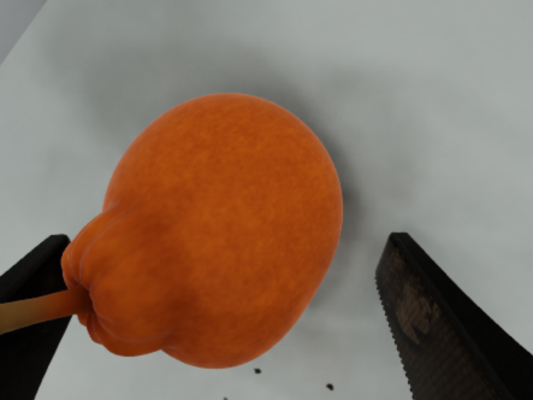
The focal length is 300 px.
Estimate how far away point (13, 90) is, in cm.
18.2
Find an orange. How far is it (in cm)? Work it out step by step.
Position in the image: (200, 203)
Opposite edges: (102, 208), (250, 361)
Span in pixels = √((250 − 102)² + (361 − 208)²) = 213 px
Physical span ≈ 5.5 cm
Depth = focal length × physical span / span in pixels = 300 × 5.5 / 213 = 7.7 cm
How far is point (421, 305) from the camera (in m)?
0.077
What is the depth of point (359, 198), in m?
0.122
